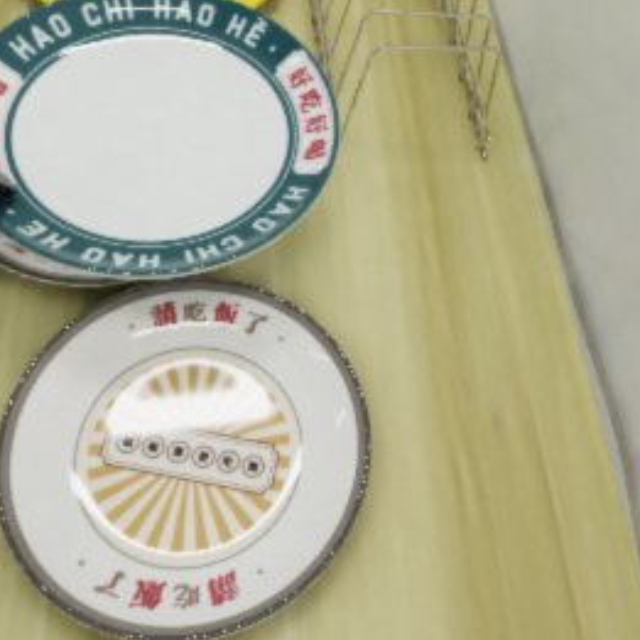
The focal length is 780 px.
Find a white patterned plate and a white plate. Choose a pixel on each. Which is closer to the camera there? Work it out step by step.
White patterned plate: pixel (209, 486), depth ≈ 38.5 cm
White plate: pixel (231, 96), depth ≈ 45.0 cm
Depths: 38.5 < 45.0
Closer: white patterned plate
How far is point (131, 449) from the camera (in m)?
0.389
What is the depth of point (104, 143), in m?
0.417
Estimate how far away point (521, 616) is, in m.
0.378
